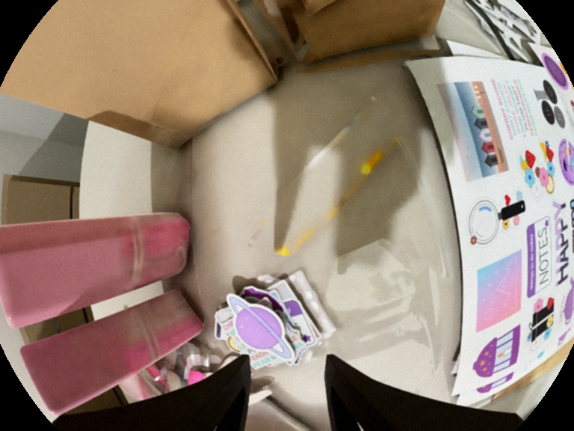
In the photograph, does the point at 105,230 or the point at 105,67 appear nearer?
the point at 105,67

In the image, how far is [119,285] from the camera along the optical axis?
8.2 cm

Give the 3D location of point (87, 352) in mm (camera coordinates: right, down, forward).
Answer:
(-97, 67, 58)

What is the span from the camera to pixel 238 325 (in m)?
0.12

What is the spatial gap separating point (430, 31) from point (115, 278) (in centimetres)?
23.5

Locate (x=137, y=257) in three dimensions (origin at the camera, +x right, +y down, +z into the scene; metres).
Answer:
(-0.077, 0.021, 0.092)

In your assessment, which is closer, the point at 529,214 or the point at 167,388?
the point at 529,214

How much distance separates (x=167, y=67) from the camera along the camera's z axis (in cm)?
7.1

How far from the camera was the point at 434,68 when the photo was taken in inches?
3.12

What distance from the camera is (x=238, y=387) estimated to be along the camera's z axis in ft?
0.18

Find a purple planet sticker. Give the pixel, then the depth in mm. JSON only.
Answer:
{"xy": [254, 321], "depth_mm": 113}

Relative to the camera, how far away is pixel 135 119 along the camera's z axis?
0.09m

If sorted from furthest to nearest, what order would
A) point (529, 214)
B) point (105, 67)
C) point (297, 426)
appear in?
point (297, 426)
point (529, 214)
point (105, 67)

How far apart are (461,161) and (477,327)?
9.5cm

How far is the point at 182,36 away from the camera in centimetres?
6.0

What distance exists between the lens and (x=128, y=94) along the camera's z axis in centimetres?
7.2

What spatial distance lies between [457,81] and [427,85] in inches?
0.88
